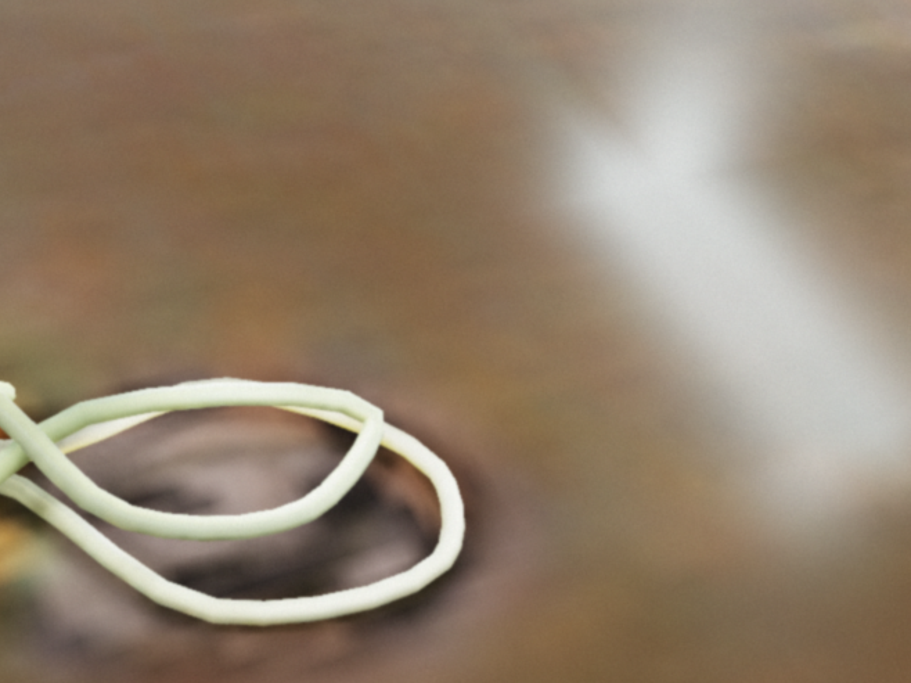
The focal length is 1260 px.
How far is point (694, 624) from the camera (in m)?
0.279
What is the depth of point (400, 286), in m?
0.332
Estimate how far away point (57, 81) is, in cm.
36.1
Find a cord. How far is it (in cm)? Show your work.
Position in the image: (61, 430)
Edge pixels: (159, 603), (178, 385)
Size in the image = sqrt((178 - 159)**2 + (603 - 385)**2) = 219 px
Real size ~ 4.5 cm
Distance = focal length * real size / size in the image = 1260 * 4.5 / 219 = 25.9 cm
